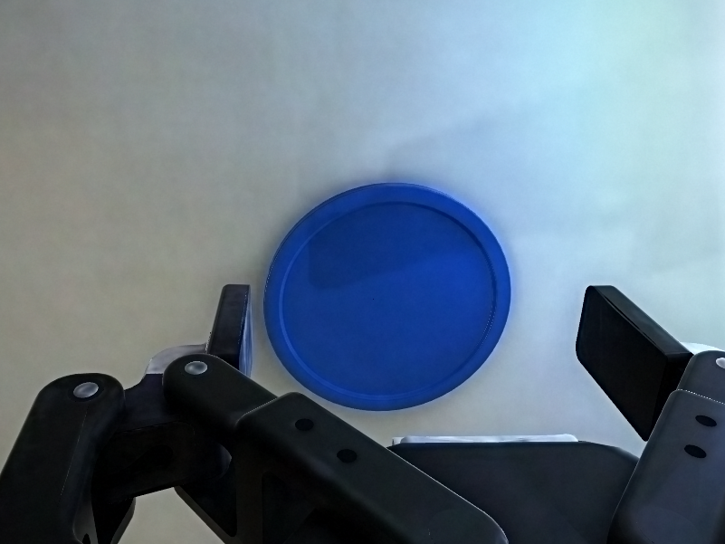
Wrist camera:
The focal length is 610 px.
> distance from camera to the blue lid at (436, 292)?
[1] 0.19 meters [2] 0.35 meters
[1]
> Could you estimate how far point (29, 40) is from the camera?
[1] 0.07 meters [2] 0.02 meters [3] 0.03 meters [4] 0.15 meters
[4]
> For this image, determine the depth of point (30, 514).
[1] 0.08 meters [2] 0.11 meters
[1]
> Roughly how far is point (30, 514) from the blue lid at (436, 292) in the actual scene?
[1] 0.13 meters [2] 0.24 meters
[1]
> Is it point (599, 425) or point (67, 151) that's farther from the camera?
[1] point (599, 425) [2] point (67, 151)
[1]
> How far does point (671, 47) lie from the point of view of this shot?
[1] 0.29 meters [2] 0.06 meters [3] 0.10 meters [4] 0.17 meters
[4]
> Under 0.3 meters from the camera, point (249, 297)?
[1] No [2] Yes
[2]
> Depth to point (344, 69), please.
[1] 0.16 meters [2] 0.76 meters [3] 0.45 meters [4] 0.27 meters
[1]
